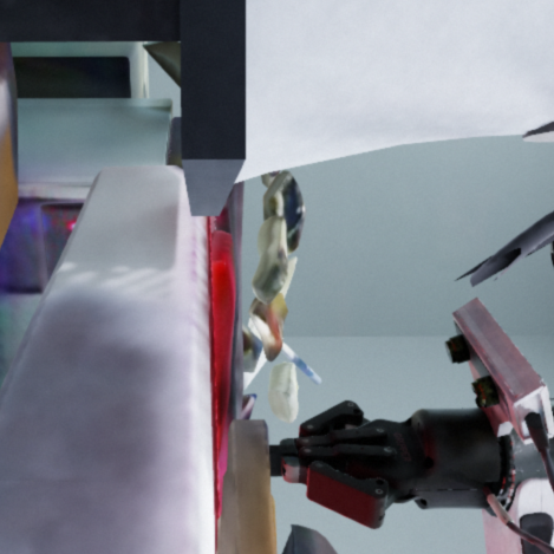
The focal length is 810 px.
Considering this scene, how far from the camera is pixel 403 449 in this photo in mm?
592

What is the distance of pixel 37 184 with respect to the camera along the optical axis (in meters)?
0.909

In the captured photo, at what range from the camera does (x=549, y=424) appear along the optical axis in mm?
508

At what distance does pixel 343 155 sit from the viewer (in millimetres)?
262

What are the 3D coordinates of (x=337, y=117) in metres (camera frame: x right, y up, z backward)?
(0.016, 0.042, -0.227)

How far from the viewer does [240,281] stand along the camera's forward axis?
25.09 inches

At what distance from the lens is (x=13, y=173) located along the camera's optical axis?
86.1cm

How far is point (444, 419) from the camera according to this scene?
0.583m

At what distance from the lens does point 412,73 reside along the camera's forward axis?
8.66 inches

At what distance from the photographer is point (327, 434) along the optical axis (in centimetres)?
62.6

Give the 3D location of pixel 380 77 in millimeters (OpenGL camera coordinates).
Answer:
(26, 50, -218)

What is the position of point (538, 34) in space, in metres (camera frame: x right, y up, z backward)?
(0.064, 0.059, -0.218)
